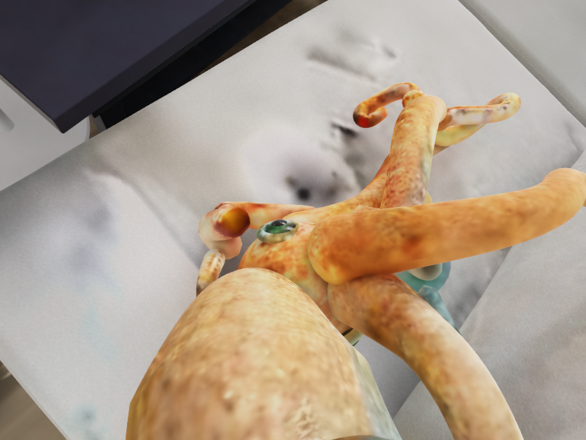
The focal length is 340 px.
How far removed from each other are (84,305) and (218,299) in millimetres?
259

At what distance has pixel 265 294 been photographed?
0.813ft

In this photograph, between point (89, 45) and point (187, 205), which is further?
point (89, 45)

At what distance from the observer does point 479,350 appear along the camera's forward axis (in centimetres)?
41.6

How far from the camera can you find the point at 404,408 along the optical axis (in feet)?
1.425

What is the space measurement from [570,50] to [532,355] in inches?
30.78

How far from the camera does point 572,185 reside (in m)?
0.272

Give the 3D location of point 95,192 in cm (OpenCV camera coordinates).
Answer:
(-26.4, -3.7, 44.5)

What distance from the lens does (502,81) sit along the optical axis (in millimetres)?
716

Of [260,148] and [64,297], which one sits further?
[260,148]

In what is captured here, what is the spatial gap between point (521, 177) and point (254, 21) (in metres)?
0.775

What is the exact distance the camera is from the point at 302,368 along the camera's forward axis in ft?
0.623

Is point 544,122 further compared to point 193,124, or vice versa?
point 544,122

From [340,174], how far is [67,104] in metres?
0.410

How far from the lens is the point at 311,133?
55.4 centimetres

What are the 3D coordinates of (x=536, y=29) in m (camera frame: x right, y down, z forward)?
(0.550, -0.432, 0.794)

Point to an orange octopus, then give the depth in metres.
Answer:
(235, 404), 0.172 metres

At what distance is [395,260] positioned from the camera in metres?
0.274
